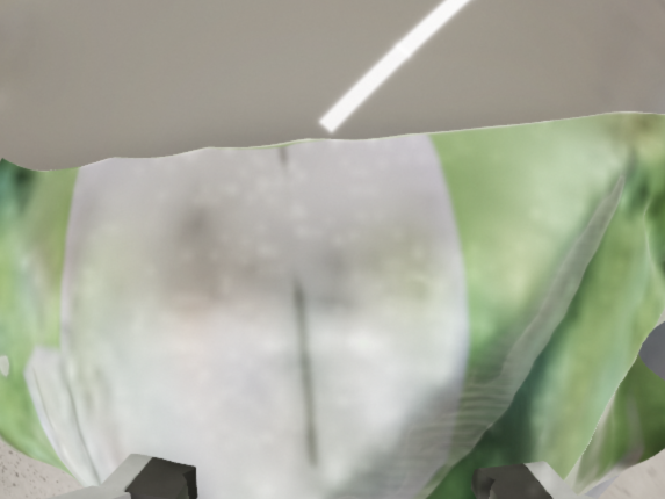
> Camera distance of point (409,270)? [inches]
~3.1 in
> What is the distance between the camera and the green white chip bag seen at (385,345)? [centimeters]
~7.5 cm
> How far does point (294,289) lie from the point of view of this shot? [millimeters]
~76 mm
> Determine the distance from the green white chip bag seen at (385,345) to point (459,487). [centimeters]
~3.6 cm
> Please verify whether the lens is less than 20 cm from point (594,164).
yes
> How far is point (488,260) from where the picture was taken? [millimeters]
~79 mm
